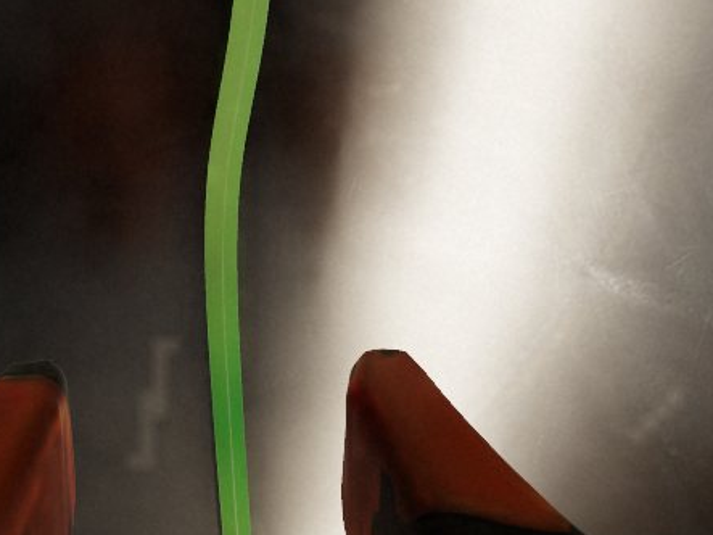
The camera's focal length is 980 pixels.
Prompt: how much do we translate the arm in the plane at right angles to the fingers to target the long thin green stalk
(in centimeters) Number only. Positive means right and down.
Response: (+0.3, -2.1)

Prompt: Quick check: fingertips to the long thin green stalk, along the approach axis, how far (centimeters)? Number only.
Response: 2.7

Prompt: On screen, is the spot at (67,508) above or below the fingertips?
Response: below

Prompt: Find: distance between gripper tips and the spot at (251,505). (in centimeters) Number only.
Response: 5.4

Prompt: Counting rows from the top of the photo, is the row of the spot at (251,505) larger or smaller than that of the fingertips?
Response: larger

